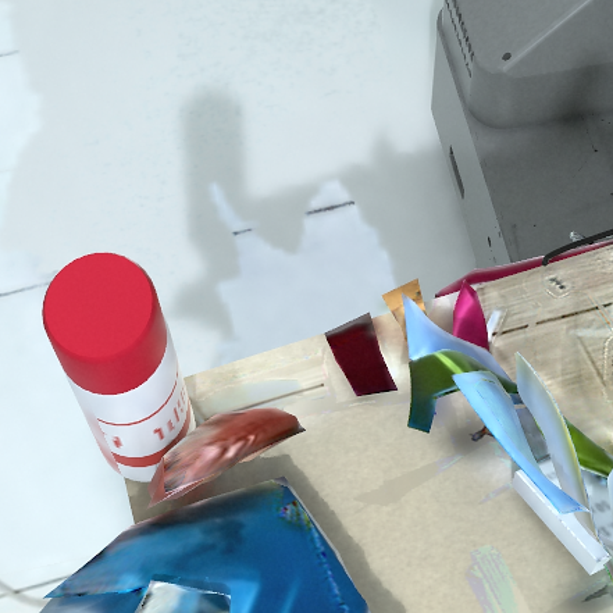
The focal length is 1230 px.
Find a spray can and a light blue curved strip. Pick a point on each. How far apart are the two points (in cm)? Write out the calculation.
Spray can: at (86, 335), depth: about 65.4 cm
Light blue curved strip: at (498, 409), depth: about 69.0 cm
Offset in the image plane: about 22.7 cm
Depth offset = 69.0 - 65.4 = 3.6 cm
Distance = sqrt(offset in the image plane^2 + depth offset^2) = sqrt(22.7^2 + 3.6^2) = 23.0 cm
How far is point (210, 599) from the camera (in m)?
0.67
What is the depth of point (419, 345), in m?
0.73
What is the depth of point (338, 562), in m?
0.71
